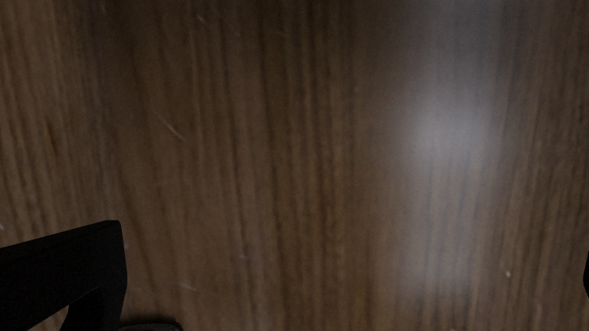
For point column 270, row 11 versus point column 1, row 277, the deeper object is point column 270, row 11.
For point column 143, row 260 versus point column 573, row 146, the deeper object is point column 143, row 260.
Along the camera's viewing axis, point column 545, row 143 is 22 centimetres out.
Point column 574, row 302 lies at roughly 24 centimetres from the camera.
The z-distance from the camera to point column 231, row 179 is 24 centimetres.
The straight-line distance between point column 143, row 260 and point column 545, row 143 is 16 centimetres.
